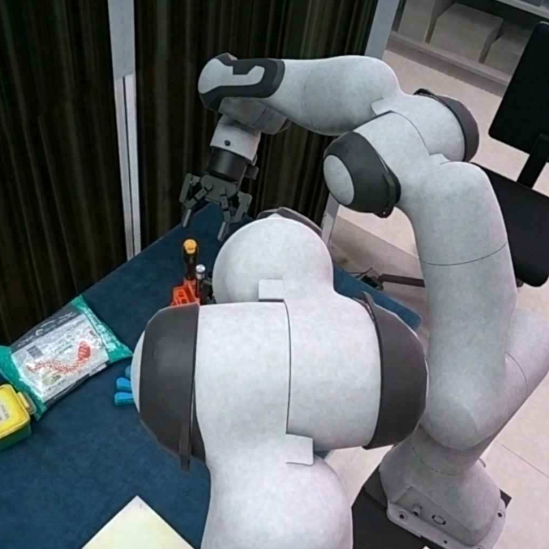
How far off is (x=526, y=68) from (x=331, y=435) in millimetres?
1915

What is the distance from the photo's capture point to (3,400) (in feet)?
3.412

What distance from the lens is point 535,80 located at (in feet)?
6.527

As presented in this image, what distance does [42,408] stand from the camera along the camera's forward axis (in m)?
1.078

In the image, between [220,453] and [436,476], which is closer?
[220,453]

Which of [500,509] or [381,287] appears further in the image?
[381,287]

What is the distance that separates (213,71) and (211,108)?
6.3 cm

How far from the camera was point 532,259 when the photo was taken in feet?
6.253

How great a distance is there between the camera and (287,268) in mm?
481

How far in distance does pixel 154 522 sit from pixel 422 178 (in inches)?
26.78

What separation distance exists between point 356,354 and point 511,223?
1.772 meters

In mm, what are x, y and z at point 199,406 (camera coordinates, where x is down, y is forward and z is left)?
(88, 403, 50)

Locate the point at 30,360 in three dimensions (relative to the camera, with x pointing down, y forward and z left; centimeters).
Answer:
(15.6, 109.8, 44.3)

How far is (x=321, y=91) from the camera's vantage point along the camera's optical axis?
0.828 m

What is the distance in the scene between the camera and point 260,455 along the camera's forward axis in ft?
1.333

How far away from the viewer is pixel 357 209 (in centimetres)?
77.7

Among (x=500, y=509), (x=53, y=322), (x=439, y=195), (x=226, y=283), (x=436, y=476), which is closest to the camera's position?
(x=226, y=283)
